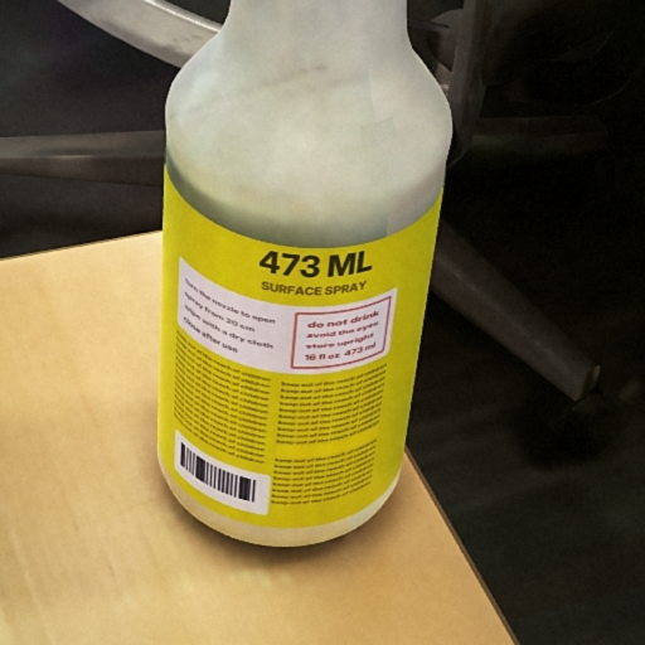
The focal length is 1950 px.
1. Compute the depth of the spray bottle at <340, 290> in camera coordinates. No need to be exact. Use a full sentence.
Seen from the camera, the spray bottle at <340, 290> lies at a depth of 46 cm.
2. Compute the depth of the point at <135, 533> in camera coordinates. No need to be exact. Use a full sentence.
Seen from the camera, the point at <135, 533> lies at a depth of 52 cm.
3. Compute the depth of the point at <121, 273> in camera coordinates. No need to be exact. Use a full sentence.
Seen from the camera, the point at <121, 273> lies at a depth of 60 cm.
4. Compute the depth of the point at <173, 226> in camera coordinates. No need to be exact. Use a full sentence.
Seen from the camera, the point at <173, 226> lies at a depth of 47 cm.
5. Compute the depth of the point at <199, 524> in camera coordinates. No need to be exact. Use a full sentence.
Seen from the camera, the point at <199, 524> lies at a depth of 53 cm.
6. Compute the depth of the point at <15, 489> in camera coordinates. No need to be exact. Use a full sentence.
Seen from the camera, the point at <15, 489> lies at a depth of 53 cm.
